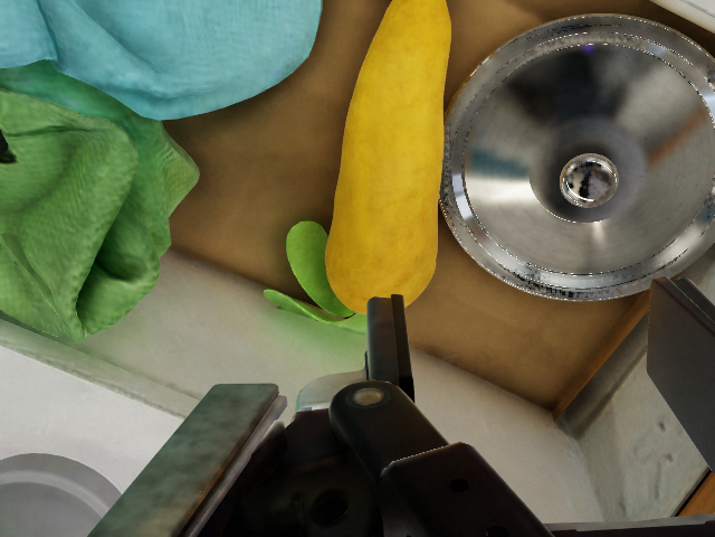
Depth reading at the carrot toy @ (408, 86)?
24.4 cm

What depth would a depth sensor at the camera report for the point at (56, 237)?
21.2 cm

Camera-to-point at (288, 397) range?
26.1 cm

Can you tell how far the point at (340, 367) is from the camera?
29.2 cm

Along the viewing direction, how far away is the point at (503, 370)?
32.9 cm

